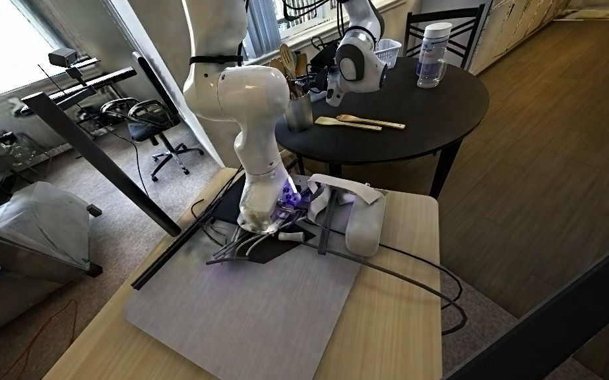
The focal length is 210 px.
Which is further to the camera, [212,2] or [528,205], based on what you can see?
[528,205]

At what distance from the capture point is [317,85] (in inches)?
30.01

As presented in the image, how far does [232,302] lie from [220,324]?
52mm

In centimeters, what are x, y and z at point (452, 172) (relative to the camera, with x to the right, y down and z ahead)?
(110.9, -13.2, 165.3)

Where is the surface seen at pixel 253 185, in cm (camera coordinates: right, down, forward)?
(-14.8, -1.2, 59.9)

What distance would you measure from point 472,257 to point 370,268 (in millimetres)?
1034

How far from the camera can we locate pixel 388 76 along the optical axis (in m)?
1.23

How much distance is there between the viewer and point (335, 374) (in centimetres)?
42.5

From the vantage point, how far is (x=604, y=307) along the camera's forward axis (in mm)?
113

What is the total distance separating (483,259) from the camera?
1210 mm

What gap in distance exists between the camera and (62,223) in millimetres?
1512

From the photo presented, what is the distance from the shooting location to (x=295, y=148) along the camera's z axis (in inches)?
35.90

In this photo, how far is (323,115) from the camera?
1055 millimetres

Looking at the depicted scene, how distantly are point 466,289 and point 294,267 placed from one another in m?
1.06

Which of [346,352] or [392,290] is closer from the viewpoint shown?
[346,352]

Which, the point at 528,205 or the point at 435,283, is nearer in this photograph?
the point at 435,283

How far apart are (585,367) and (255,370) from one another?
1.33 metres
